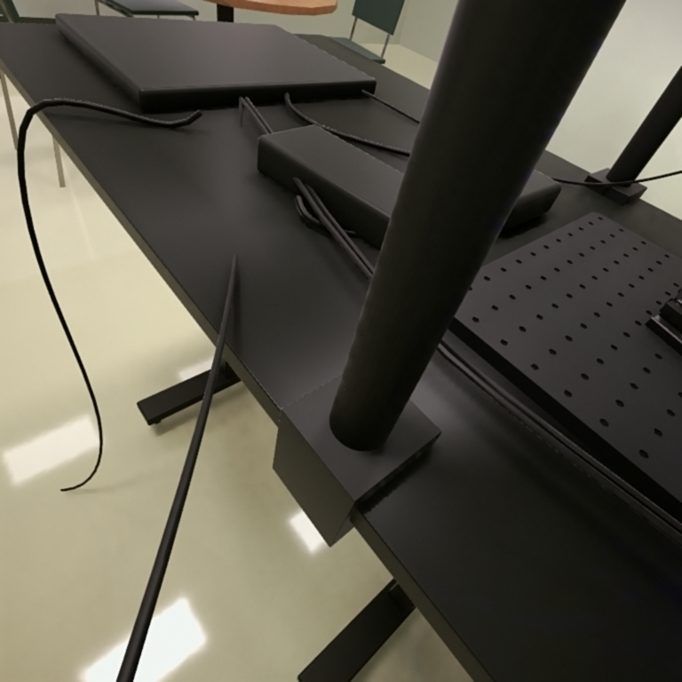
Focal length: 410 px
The distance between the lens and the flat black slab seen at (x=185, y=59) is 52 cm.
Relative to the camera, the surface at (x=41, y=526) sits at a depth of 91 cm.
The surface at (x=465, y=144) sits 10 cm from the camera.
As the crow flies, the flat black slab seen at (x=185, y=59) to the surface at (x=284, y=34) is 27 cm.
